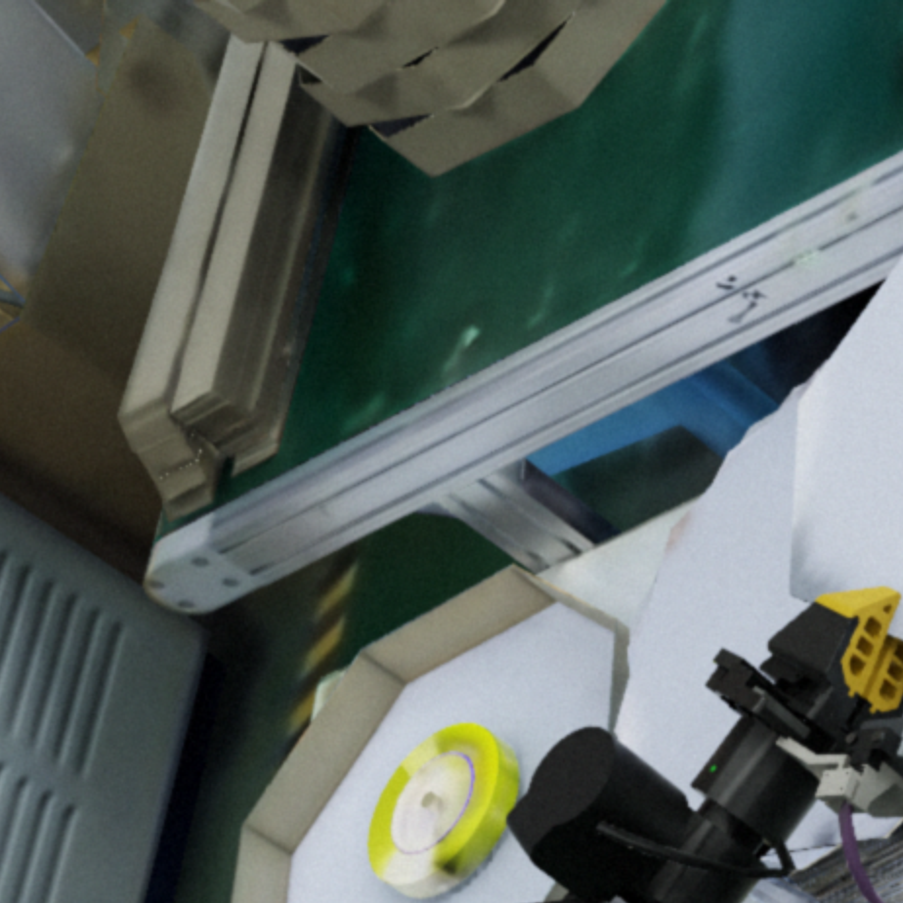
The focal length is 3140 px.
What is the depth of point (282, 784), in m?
2.241
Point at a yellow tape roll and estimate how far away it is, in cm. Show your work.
Pixel: (444, 843)
Endpoints: (392, 887), (494, 733)
Span in pixels = sqrt((494 - 392)^2 + (887 - 733)^2) = 185 px
Actual span ≈ 12.3 cm
Distance = focal length * actual span / span in pixels = 3140 * 12.3 / 185 = 208.8 cm
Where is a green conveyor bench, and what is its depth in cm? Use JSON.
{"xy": [757, 143], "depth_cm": 203.8}
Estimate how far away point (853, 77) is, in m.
2.002
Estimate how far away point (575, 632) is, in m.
2.168
